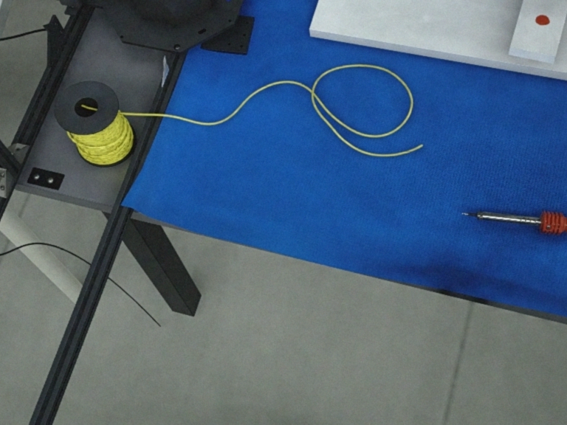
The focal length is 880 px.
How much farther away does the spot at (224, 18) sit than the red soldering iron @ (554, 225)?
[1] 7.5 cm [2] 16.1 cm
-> [2] 16.1 cm
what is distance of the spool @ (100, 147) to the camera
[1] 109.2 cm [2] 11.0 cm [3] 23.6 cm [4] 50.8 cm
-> [1] 109.2 cm
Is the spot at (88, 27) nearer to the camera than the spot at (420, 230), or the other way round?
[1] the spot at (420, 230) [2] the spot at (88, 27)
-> [1] the spot at (420, 230)
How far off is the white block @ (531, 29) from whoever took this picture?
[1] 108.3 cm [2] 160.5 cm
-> [1] 108.3 cm
